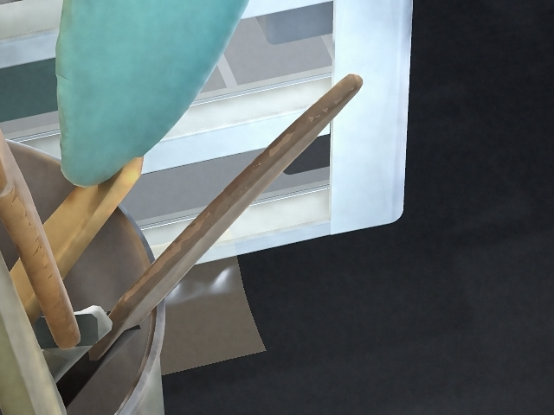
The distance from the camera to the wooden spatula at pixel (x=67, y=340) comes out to 374 mm.
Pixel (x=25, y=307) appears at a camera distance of 487 mm.
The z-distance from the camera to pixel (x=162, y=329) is 454 mm.
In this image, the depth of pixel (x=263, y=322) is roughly 661 mm.
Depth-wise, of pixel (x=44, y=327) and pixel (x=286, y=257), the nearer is pixel (x=44, y=327).
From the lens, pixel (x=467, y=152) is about 719 mm away.
